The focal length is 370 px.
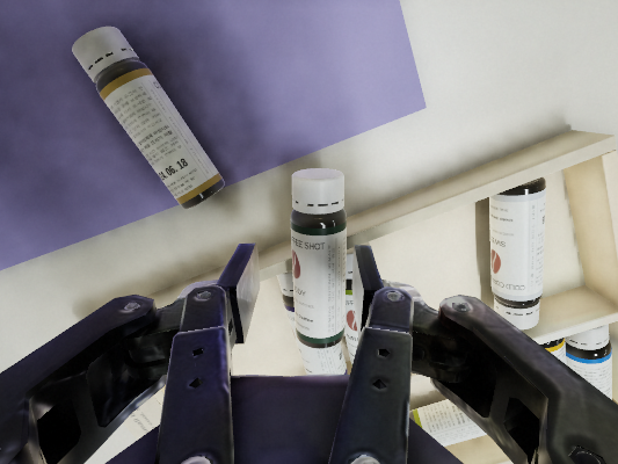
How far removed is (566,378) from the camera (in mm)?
76

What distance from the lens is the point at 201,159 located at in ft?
0.551

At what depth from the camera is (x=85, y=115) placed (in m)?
0.179

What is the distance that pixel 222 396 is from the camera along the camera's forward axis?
69mm

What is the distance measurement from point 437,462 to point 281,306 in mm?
156

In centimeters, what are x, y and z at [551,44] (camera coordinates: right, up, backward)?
(10.8, 8.3, -15.9)

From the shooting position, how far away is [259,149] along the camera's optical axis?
18.1 cm

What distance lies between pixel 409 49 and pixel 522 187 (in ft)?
0.258

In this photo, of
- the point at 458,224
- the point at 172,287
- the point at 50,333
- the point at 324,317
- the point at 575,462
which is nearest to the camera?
the point at 575,462

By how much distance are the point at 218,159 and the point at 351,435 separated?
5.96 inches

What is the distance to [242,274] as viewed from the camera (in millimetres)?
124

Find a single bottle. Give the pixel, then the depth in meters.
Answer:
[160,146], 0.160 meters

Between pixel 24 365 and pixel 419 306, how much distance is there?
0.329 feet

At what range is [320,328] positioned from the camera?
0.161 metres

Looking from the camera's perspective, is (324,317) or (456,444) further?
(456,444)

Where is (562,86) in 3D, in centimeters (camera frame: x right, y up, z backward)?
(11.7, 6.7, -16.5)

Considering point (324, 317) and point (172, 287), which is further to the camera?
point (172, 287)

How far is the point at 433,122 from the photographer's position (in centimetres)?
17.4
